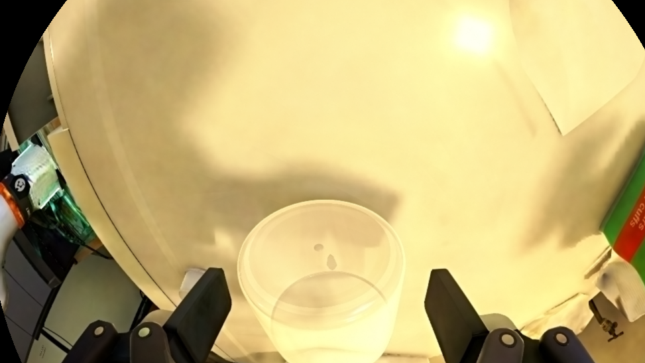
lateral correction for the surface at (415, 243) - Right.
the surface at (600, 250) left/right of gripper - Right.
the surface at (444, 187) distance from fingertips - 6.6 cm.
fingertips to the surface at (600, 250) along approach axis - 3.4 cm.
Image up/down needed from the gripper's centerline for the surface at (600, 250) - Down.
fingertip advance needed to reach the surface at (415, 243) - 2.6 cm.
